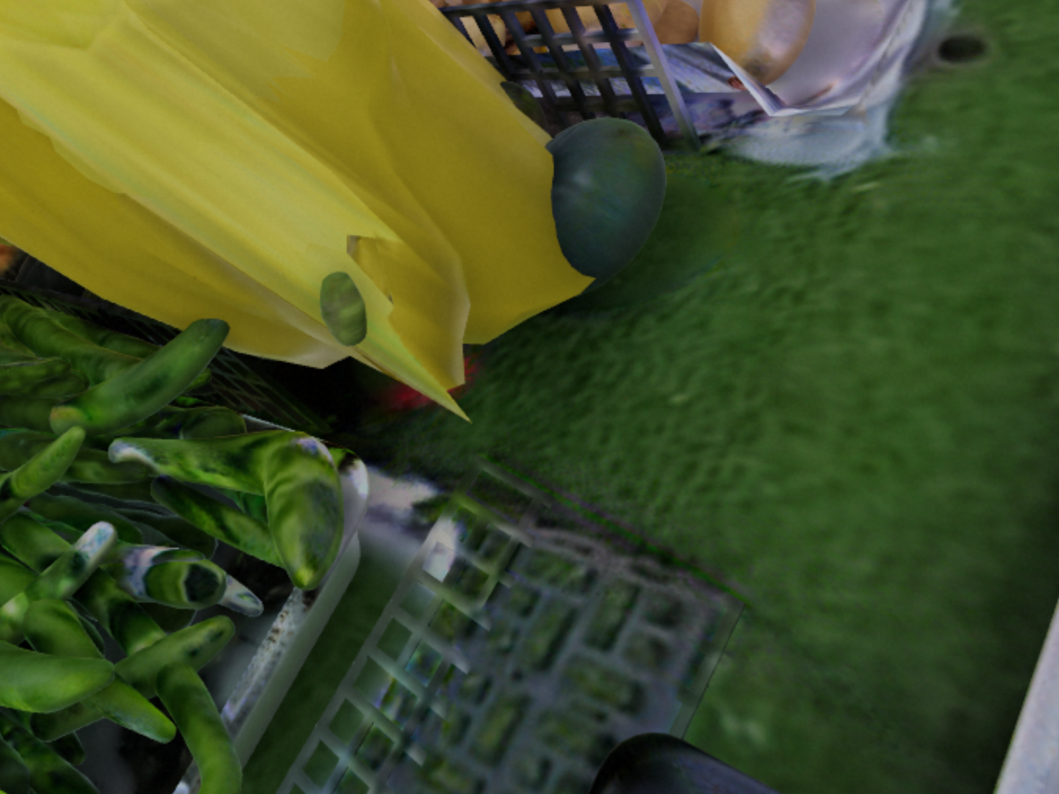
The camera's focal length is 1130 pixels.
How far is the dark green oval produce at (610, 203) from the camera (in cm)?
60.1
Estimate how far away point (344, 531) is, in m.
0.519
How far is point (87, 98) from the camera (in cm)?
46.5
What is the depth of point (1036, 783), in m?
0.349
